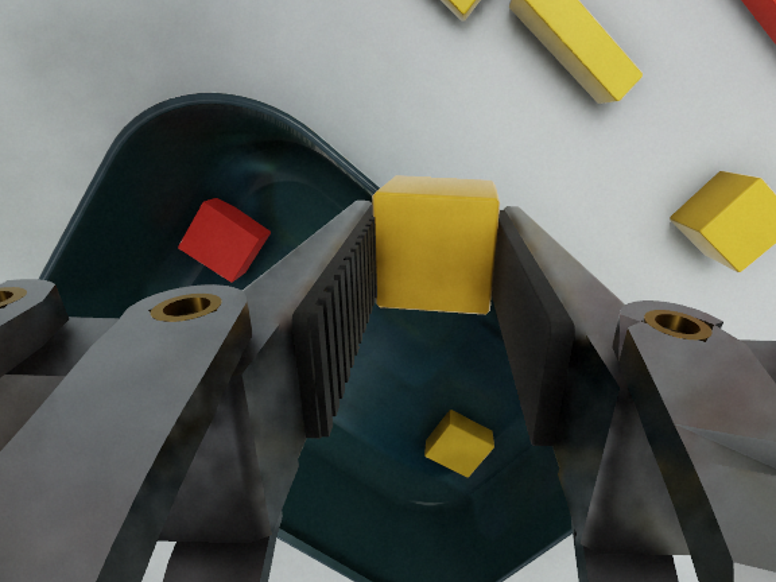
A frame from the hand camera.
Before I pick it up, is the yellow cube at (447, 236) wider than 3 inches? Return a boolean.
false
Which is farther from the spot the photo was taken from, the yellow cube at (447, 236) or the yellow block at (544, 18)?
yellow block
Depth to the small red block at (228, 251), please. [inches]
7.3
